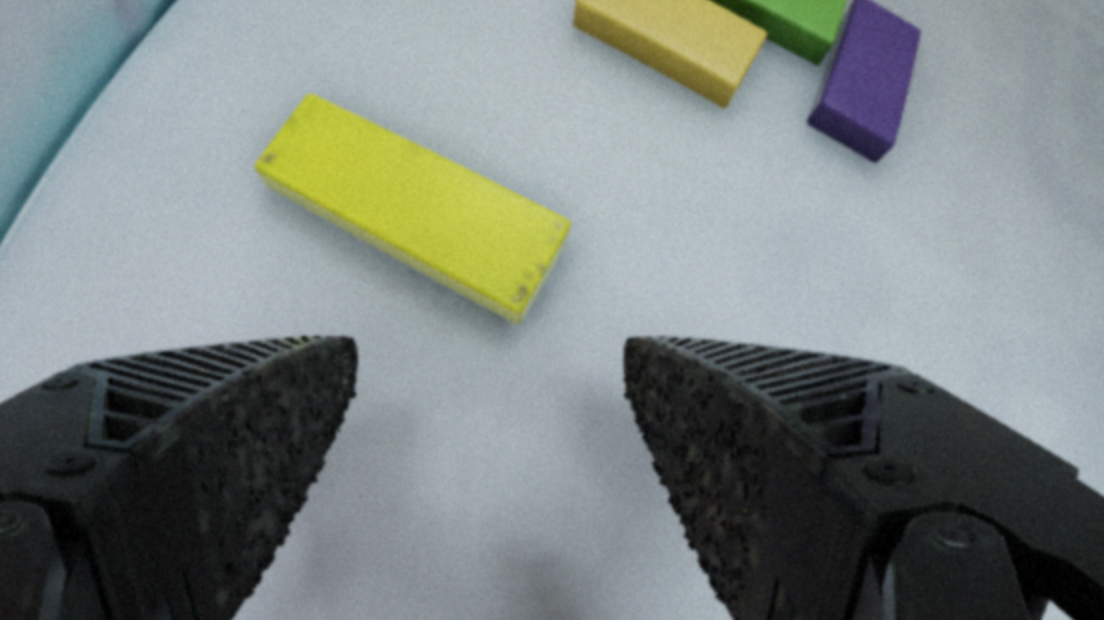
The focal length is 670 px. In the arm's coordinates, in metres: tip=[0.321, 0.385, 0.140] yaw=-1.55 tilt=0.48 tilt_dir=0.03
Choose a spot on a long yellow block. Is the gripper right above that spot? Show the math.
Long yellow block: pixel (339, 165)
Spot straight below the gripper: (496, 405)
Gap right in the picture ~ -0.046 m
Gap up in the picture ~ 0.067 m
Picture right, in the arm's axes = (cos(yaw), sin(yaw)) = (cos(-1.55), sin(-1.55)) = (0.021, -1.000)
Picture up, in the arm's axes = (-sin(yaw), cos(yaw)) = (1.000, 0.021)
Move = gap right * picture right + gap up * picture up = -0.046 * (0.021, -1.000) + 0.067 * (1.000, 0.021) = (0.066, 0.047) m
Target = tip + move = (0.321, 0.385) + (0.066, 0.047) = (0.387, 0.432) m
Distance to move = sqrt(0.066**2 + 0.047**2) = 0.081 m
Lined up (within 0.02 m)? 0.081 >= 0.02, so no
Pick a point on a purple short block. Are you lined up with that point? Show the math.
Purple short block: pixel (847, 93)
Spot straight below the gripper: (496, 405)
Gap right in the picture ~ 0.117 m
Gap up in the picture ~ 0.096 m
Picture right, in the arm's axes = (cos(yaw), sin(yaw)) = (cos(-1.55), sin(-1.55)) = (0.021, -1.000)
Picture up, in the arm's axes = (-sin(yaw), cos(yaw)) = (1.000, 0.021)
Move = gap right * picture right + gap up * picture up = 0.117 * (0.021, -1.000) + 0.096 * (1.000, 0.021) = (0.098, -0.115) m
Target = tip + move = (0.321, 0.385) + (0.098, -0.115) = (0.419, 0.270) m
Distance to move = sqrt(0.098**2 + (-0.115)**2) = 0.151 m
Lined up (within 0.02 m)? 0.151 >= 0.02, so no
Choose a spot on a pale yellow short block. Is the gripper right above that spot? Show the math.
Pale yellow short block: pixel (635, 7)
Spot straight below the gripper: (496, 405)
Gap right in the picture ~ 0.046 m
Gap up in the picture ~ 0.126 m
Picture right, in the arm's axes = (cos(yaw), sin(yaw)) = (cos(-1.55), sin(-1.55)) = (0.021, -1.000)
Picture up, in the arm's axes = (-sin(yaw), cos(yaw)) = (1.000, 0.021)
Move = gap right * picture right + gap up * picture up = 0.046 * (0.021, -1.000) + 0.126 * (1.000, 0.021) = (0.127, -0.043) m
Target = tip + move = (0.321, 0.385) + (0.127, -0.043) = (0.448, 0.342) m
Distance to move = sqrt(0.127**2 + (-0.043)**2) = 0.134 m
Lined up (within 0.02 m)? 0.134 >= 0.02, so no
